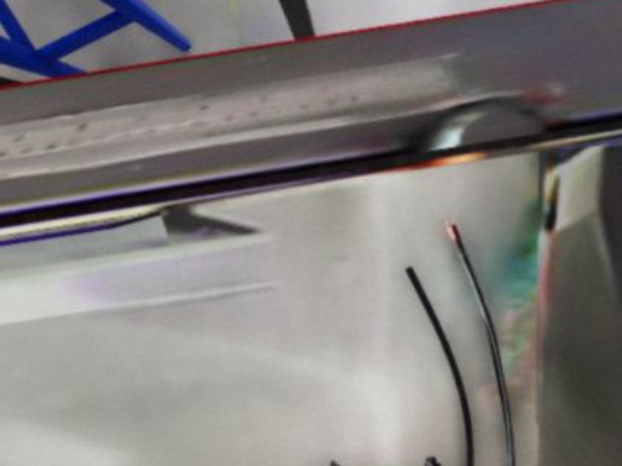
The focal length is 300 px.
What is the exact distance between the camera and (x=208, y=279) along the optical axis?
12.8cm

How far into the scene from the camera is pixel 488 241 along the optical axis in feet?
0.359

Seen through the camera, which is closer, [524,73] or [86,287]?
[524,73]

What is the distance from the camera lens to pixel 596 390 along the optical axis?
0.085 metres

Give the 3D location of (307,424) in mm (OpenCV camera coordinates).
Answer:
(0, 92, 139)

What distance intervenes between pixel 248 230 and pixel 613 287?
0.410 ft

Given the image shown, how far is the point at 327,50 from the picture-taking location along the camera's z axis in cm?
13.8

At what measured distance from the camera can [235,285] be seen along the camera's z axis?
12.7 centimetres

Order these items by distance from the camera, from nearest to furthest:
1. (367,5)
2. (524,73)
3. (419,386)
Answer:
1. (524,73)
2. (419,386)
3. (367,5)

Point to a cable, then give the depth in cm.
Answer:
[495,349], 11.4 cm

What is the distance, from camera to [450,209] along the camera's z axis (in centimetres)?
10.9

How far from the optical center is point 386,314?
12.2 cm

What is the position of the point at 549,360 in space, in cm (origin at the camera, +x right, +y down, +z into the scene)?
(10.3, 5.5, 10.8)

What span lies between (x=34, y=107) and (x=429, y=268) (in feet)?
0.613

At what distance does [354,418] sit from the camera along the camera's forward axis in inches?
5.34

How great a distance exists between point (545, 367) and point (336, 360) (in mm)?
93

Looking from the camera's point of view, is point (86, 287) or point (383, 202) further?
point (86, 287)

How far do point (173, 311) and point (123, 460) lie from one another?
0.284ft
